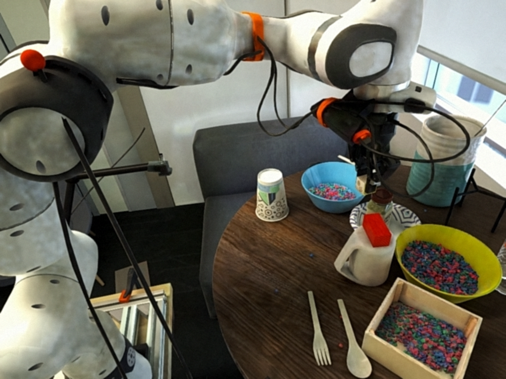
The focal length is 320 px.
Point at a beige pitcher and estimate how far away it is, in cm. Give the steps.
Pixel: (360, 249)
Endpoints: (342, 248), (391, 261)
Apparent span = √((391 - 342)² + (261 - 248)²) = 51 px
Physical span ≈ 9.1 cm
Depth = focal length · physical span / apparent span = 320 · 9.1 / 51 = 57.1 cm
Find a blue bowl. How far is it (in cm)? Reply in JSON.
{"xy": [337, 176], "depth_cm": 89.3}
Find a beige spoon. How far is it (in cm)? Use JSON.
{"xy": [354, 355], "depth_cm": 52.7}
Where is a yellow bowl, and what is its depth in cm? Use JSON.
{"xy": [485, 261], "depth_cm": 60.0}
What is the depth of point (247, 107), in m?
2.153
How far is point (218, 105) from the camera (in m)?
2.126
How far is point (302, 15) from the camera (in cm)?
50.8
